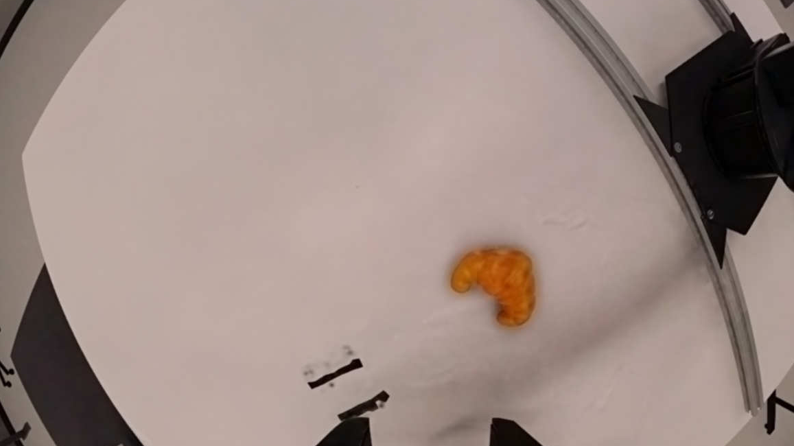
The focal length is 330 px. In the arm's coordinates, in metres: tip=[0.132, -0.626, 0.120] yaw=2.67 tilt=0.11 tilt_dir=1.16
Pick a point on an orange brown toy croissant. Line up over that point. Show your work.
Orange brown toy croissant: at (508, 279)
Spot straight below the gripper: (428, 351)
Offset right in the picture ≈ 0.050 m
Offset up in the picture ≈ 0.059 m
Picture right, in the arm's axes = (cos(yaw), sin(yaw)) = (cos(2.67), sin(2.67)) = (-0.891, 0.454)
Picture up, in the arm's axes = (-sin(yaw), cos(yaw)) = (-0.454, -0.891)
Move = offset right × picture right + offset up × picture up = 0.050 × (-0.891, 0.454) + 0.059 × (-0.454, -0.891) = (-0.071, -0.030) m
Goal = tip + move = (0.132, -0.626) + (-0.071, -0.030) = (0.061, -0.656) m
Distance to move = √((-0.071)² + (-0.030)²) = 0.077 m
Already lined up (within 0.02 m)? 0.077 ≥ 0.02, so no
